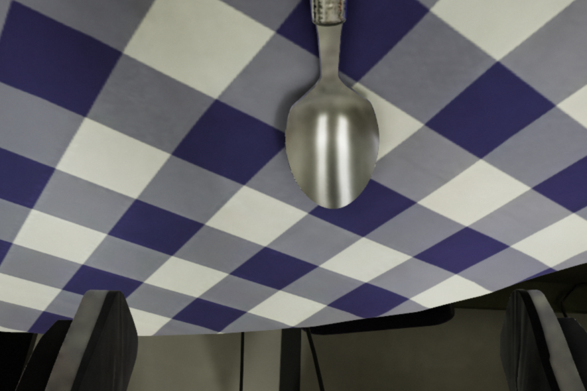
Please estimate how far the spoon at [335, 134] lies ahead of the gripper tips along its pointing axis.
around 12 cm
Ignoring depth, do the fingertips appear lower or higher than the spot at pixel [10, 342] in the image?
higher
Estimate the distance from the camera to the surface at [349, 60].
around 23 cm
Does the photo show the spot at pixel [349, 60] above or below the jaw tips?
above
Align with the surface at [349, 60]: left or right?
right
